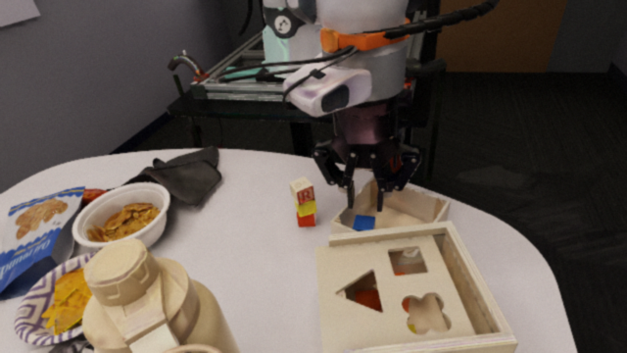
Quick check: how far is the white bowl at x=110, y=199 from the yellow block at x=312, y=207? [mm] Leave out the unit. 371
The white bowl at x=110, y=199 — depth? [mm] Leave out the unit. 634
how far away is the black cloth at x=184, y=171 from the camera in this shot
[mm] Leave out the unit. 687
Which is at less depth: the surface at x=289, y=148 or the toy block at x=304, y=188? toy block at x=304, y=188
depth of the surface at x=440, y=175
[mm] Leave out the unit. 1856
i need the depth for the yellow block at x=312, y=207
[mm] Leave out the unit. 573
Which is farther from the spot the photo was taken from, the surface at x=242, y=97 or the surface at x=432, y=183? surface at x=432, y=183
